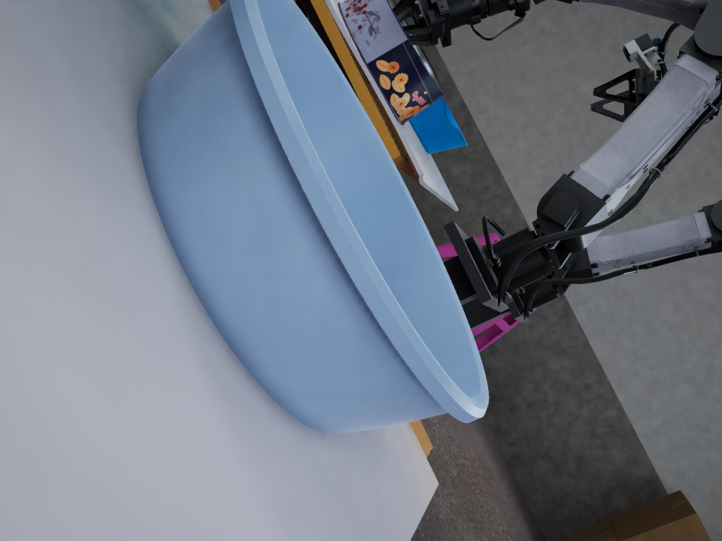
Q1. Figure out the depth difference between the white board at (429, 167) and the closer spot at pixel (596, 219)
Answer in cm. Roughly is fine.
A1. ~31 centimeters

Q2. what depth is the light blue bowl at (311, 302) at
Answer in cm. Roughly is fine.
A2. ~23 centimeters

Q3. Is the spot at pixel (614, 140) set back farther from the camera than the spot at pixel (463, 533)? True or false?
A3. False

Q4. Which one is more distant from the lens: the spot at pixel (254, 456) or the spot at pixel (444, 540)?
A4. The spot at pixel (444, 540)

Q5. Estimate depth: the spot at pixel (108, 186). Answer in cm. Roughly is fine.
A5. ~22 centimeters

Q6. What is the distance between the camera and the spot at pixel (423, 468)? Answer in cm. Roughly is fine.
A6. ~41 centimeters

